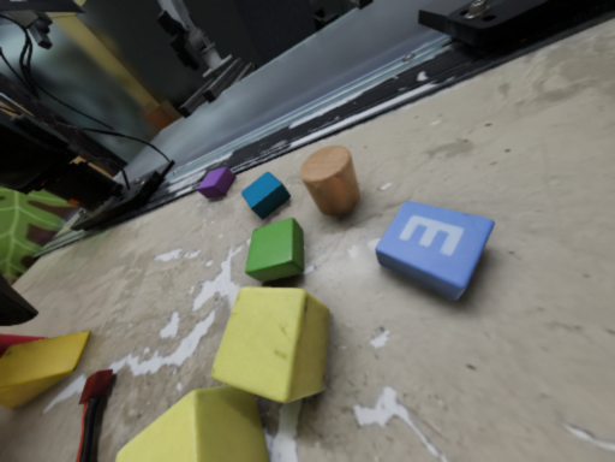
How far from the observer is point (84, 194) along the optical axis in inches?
10.65

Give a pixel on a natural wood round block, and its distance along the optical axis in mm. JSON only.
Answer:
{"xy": [338, 197], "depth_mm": 98}

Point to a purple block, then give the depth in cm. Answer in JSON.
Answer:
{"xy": [224, 182], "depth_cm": 18.6}

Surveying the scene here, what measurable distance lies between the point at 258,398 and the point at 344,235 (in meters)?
0.083

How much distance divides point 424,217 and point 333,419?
0.264ft

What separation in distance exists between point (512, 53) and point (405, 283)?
188 mm

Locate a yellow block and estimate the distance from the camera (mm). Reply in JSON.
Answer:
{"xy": [16, 389], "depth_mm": 119}

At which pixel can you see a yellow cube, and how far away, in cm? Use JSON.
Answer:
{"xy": [282, 362], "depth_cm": 5.0}

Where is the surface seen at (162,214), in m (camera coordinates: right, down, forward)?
(-0.185, -0.021, 0.230)

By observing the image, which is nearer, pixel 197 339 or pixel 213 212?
pixel 197 339

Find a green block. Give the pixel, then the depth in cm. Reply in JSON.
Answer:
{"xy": [285, 255], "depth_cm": 9.0}

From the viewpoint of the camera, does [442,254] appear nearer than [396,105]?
Yes

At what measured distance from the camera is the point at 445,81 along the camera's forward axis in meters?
0.141

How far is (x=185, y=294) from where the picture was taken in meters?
0.128

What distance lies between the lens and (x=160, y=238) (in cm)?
19.4

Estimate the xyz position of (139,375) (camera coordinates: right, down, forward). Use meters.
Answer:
(-0.098, 0.084, 0.105)

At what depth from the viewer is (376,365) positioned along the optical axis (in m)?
0.065

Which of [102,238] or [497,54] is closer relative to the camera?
[497,54]

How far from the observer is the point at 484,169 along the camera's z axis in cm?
9.0

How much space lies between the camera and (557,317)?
54 millimetres

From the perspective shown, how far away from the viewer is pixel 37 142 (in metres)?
0.220

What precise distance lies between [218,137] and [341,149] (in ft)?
1.013

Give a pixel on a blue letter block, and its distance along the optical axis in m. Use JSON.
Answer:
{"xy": [425, 236], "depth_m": 0.068}
